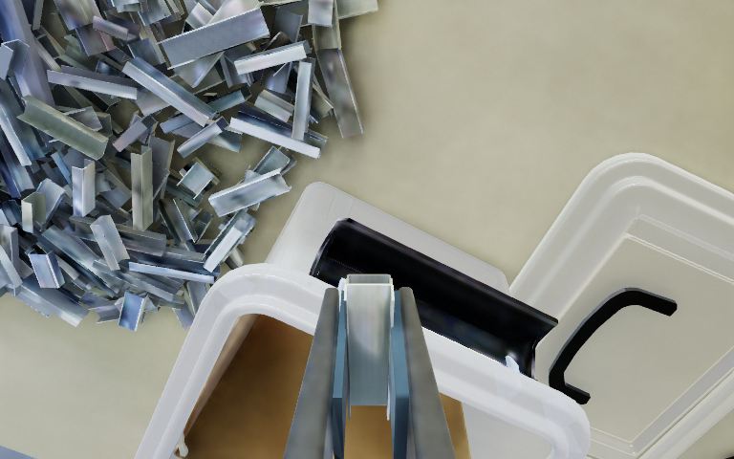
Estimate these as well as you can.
Seen from the wrist camera, the metal strip at x=74, y=252 is offset from the fingertips by 18.2 cm left.
The remaining forward travel before the fingers are even with the metal strip at x=74, y=252 is 15.3 cm.
